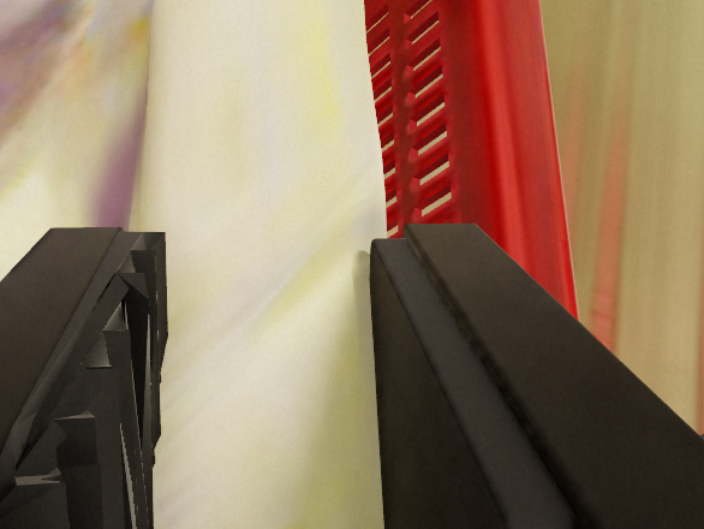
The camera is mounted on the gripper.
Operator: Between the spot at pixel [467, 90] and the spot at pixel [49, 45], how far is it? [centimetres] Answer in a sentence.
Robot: Taking depth into account, the spot at pixel [49, 45] and the spot at pixel [467, 90] are 9.3 centimetres apart.
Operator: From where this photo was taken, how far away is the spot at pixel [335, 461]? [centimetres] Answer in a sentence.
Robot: The spot at pixel [335, 461] appears at a camera distance of 7.2 centimetres.
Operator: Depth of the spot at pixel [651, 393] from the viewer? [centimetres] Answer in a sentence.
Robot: Looking through the camera, the spot at pixel [651, 393] is about 4.8 centimetres away.
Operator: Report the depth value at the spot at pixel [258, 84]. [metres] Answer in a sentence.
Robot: The spot at pixel [258, 84] sits 0.083 metres from the camera.
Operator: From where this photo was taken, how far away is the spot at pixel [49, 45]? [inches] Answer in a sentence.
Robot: The spot at pixel [49, 45] appears at a camera distance of 4.6 inches.
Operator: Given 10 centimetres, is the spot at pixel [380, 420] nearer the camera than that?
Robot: yes
